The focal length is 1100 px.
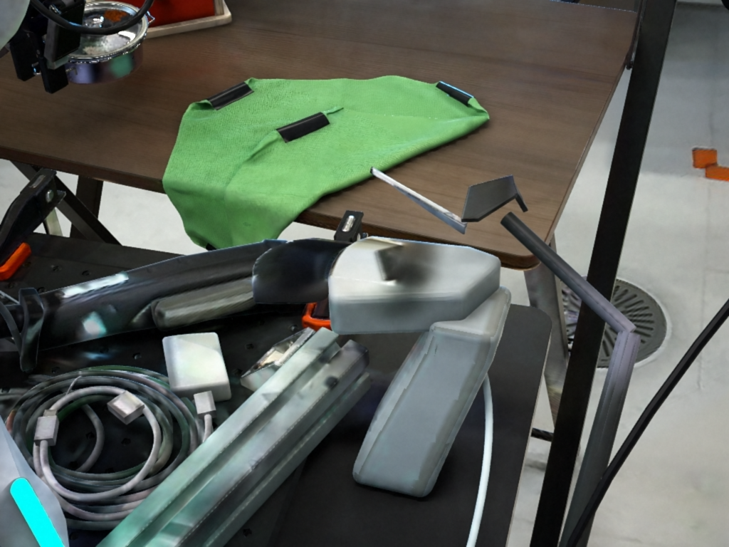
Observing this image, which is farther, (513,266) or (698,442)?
(698,442)

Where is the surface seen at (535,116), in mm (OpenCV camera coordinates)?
(163, -150, 1053)

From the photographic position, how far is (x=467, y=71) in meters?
1.122

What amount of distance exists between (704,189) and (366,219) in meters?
1.370

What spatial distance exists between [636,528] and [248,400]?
0.999 meters

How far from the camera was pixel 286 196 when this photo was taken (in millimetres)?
958

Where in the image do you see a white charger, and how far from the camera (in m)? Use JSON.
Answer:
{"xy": [193, 355], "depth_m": 0.752}

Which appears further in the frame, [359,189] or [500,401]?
[359,189]

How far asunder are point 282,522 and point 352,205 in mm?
349

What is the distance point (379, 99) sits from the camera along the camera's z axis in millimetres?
1086

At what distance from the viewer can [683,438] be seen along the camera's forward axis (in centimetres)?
165.9

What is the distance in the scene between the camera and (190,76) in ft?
3.730

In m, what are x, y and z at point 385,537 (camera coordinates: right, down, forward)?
(0.013, 0.161, 0.672)

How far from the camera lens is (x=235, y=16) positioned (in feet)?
4.053

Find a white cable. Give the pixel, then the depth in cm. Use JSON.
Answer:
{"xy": [475, 528], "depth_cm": 63.6}

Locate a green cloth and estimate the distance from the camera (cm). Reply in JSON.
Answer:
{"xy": [249, 134], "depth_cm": 104.3}

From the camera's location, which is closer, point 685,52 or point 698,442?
point 698,442

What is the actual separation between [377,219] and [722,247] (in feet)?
4.060

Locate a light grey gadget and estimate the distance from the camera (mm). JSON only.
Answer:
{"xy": [441, 384], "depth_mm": 646}

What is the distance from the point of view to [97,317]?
76.3 cm

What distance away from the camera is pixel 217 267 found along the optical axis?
0.772 m
